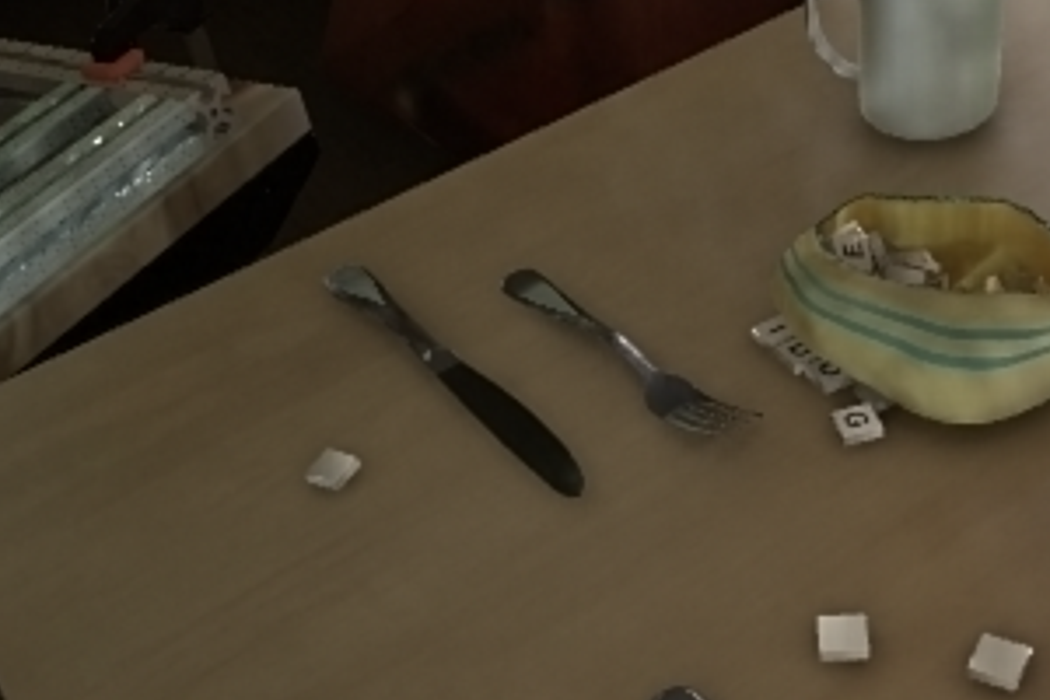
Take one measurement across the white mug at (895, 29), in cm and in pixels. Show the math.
Actual size ≈ 11.4 cm
Opposite edges: (808, 29), (1001, 29)
Size in the image = 1001 − 808 = 193 px
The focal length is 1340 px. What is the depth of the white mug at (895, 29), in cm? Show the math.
Distance from the camera = focal length × actual size ÷ size in the image = 1340 × 11.4 ÷ 193 = 79.2 cm
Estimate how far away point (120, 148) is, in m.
0.816
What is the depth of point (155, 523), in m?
0.638
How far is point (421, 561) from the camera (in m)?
0.595
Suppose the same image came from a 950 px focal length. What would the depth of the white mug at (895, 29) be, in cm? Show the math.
Distance from the camera = focal length × actual size ÷ size in the image = 950 × 11.4 ÷ 193 = 56.1 cm
